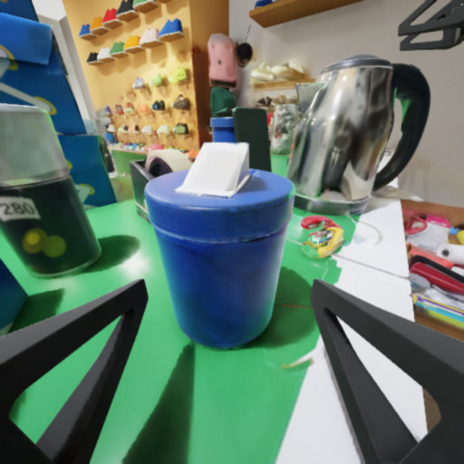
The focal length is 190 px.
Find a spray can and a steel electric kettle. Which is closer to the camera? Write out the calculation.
Spray can: pixel (61, 246), depth: about 17.8 cm
Steel electric kettle: pixel (350, 99), depth: about 25.4 cm
Compare the depths: 17.8 < 25.4
Answer: spray can
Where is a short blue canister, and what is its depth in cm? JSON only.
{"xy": [227, 288], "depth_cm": 9.9}
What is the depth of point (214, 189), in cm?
9.3
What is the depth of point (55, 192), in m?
0.16
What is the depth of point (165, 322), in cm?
14.8
